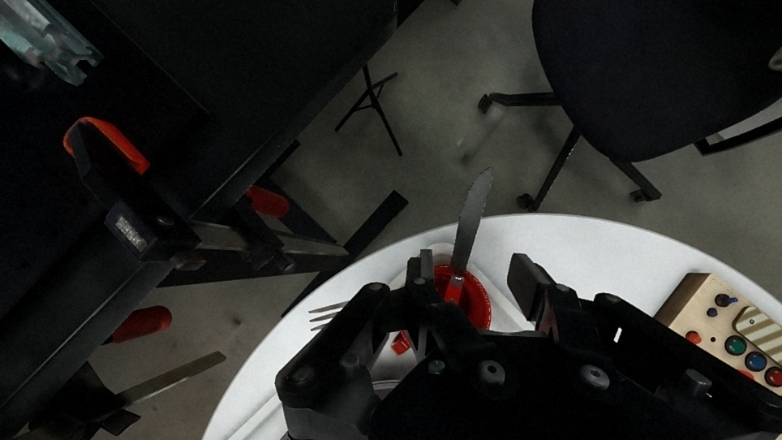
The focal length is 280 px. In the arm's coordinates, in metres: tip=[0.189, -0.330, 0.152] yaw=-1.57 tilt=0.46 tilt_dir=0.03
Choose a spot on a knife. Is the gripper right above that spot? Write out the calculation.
Knife: at (461, 260)
Spot straight below the gripper: (451, 265)
Gap right in the picture ≈ 0.009 m
Gap up in the picture ≈ 0.005 m
Picture right, in the arm's axes = (cos(yaw), sin(yaw)) = (cos(-1.57), sin(-1.57)) = (0.001, -1.000)
Picture up, in the arm's axes = (-sin(yaw), cos(yaw)) = (1.000, 0.001)
Move = gap right · picture right + gap up · picture up = 0.009 · (0.001, -1.000) + 0.005 · (1.000, 0.001) = (0.005, -0.009) m
Target = tip + move = (0.189, -0.330) + (0.005, -0.009) = (0.194, -0.339) m
Length of the move = √(0.005² + (-0.009)²) = 0.010 m
Lined up (within 0.02 m)? 0.010 < 0.02, so yes
